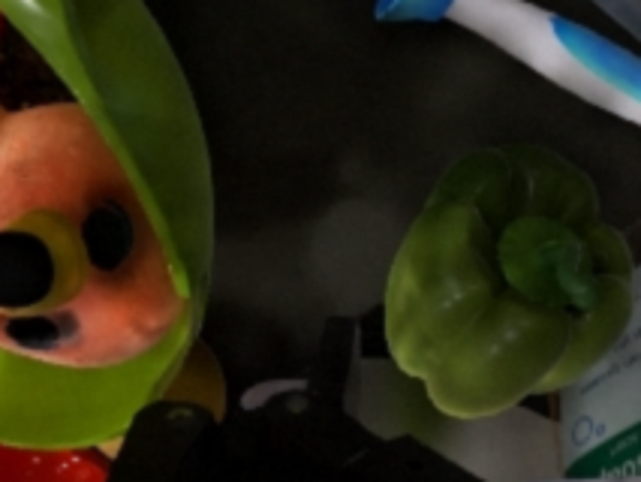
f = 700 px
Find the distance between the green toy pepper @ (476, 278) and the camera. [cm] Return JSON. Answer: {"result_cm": 18.5}
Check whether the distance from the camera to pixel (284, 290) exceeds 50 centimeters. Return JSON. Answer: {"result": false}
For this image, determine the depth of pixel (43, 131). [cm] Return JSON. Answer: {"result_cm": 17.1}
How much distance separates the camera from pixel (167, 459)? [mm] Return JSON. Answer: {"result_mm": 100}
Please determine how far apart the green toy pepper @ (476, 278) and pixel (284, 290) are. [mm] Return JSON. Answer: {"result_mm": 120}
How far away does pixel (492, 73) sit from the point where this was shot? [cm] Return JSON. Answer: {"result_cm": 20.9}
